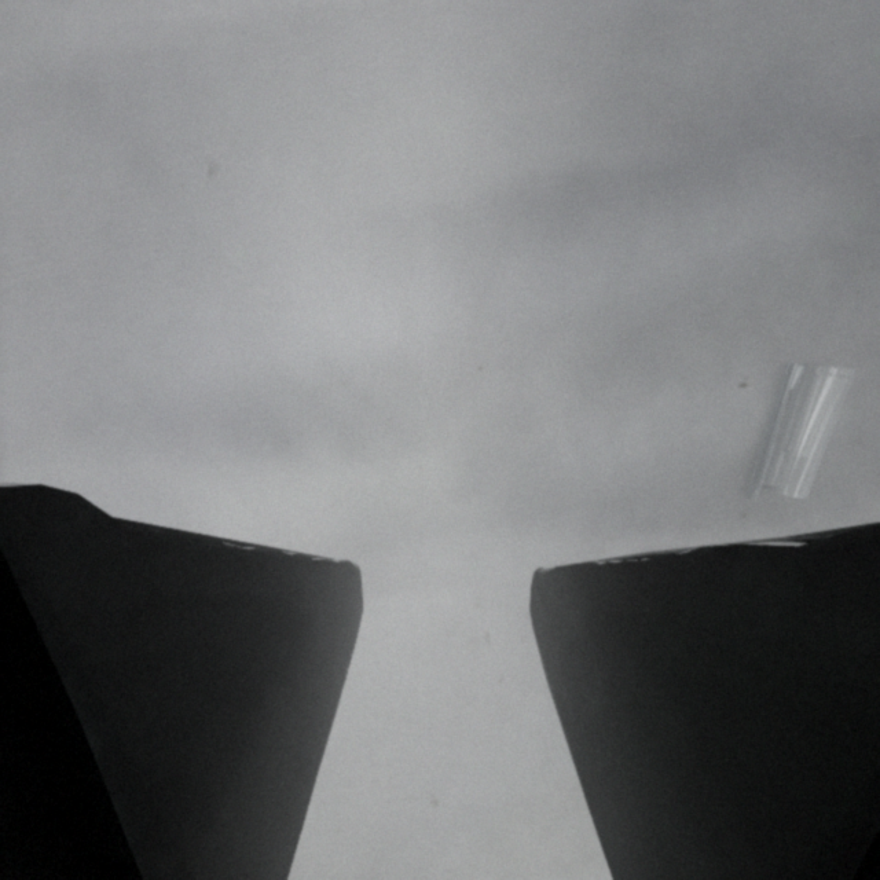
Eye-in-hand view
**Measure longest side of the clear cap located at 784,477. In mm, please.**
Around 39 mm, longest side.

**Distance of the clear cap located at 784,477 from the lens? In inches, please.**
Looks like 5.0 in.

